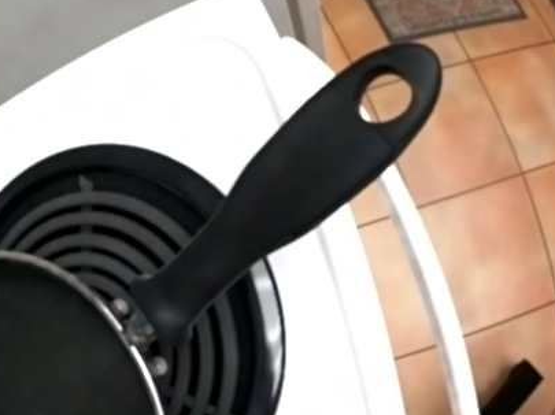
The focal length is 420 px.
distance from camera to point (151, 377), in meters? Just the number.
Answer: 0.17
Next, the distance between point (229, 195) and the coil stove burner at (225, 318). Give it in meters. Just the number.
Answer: 0.09
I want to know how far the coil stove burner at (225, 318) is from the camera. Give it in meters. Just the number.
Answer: 0.21
